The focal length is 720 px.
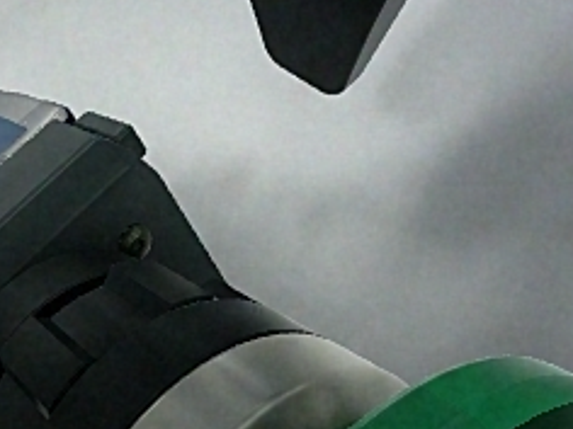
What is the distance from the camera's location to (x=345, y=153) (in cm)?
10.6

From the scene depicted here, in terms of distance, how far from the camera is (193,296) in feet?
0.172

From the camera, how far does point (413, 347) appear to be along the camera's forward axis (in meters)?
0.081

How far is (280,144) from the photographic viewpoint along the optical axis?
0.368 ft

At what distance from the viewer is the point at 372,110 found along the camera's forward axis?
0.111 metres

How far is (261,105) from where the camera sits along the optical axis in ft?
0.396

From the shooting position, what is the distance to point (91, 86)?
5.76 inches

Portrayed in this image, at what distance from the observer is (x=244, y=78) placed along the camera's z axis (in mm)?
128

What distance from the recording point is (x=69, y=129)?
0.068 m
